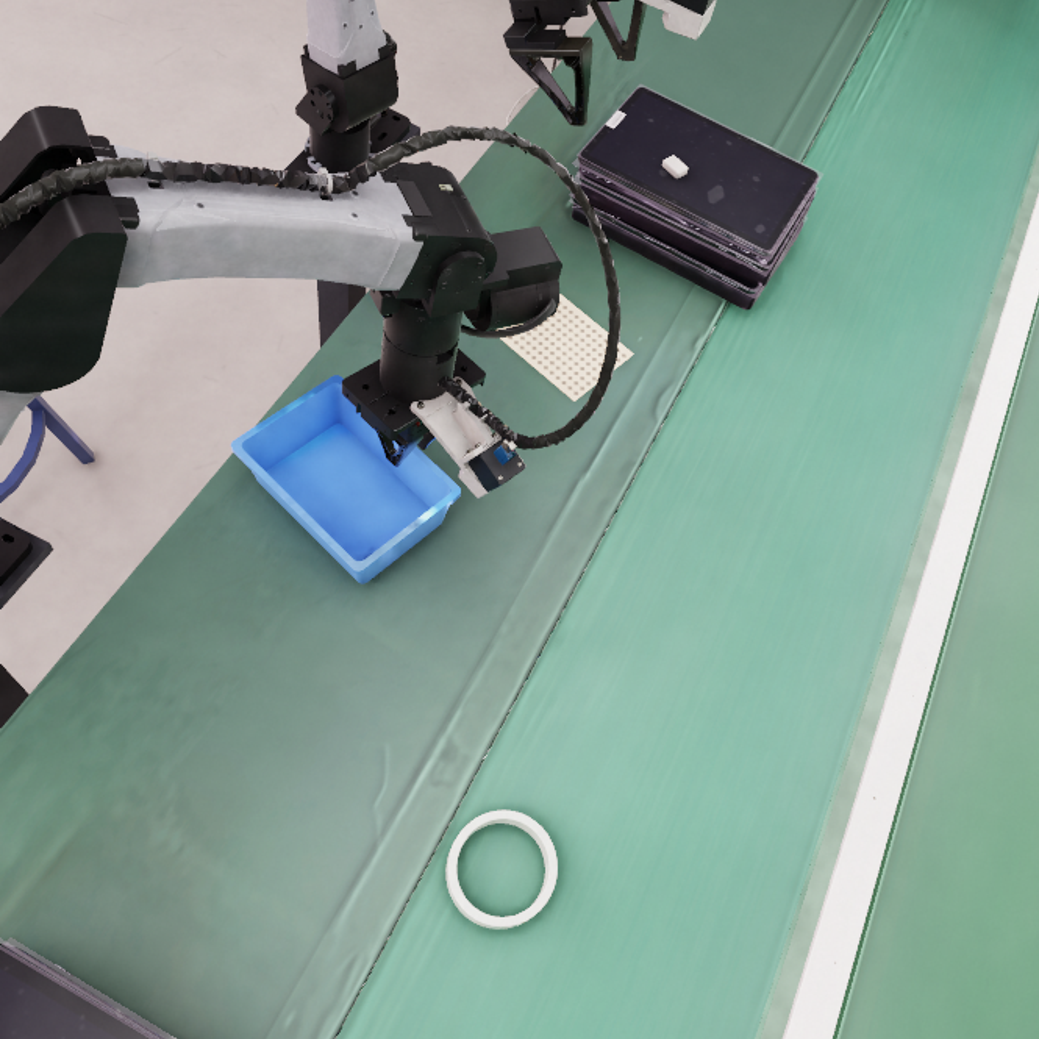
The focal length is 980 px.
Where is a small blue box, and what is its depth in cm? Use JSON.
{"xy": [297, 466], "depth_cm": 91.6}
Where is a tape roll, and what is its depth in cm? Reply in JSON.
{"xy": [453, 855], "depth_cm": 75.6}
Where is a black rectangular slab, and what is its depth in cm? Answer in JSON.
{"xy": [749, 208], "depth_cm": 107.4}
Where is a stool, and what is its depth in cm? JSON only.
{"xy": [63, 433], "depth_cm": 155.1}
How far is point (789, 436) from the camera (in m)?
1.049
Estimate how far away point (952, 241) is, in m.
1.261
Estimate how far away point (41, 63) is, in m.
2.042
